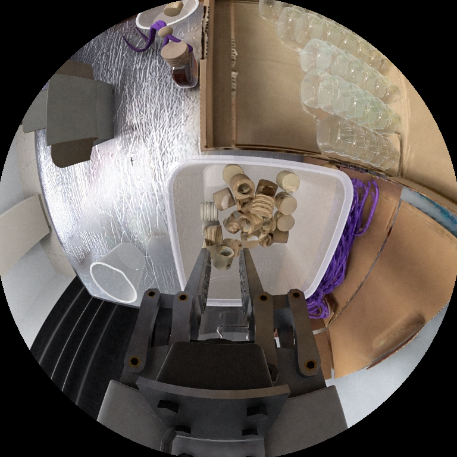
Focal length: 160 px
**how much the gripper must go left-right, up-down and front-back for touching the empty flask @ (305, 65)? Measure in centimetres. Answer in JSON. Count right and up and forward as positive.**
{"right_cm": 7.6, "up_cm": 19.2, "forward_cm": 2.2}

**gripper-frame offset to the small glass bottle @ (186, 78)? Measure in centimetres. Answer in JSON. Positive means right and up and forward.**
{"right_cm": -3.0, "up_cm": 15.8, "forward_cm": 0.8}

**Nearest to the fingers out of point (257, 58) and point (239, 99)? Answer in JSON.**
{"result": "point (239, 99)"}

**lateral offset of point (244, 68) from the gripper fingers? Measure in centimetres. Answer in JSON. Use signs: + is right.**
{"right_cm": 1.9}

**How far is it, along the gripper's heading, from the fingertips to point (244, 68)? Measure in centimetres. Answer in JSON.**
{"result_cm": 3.5}

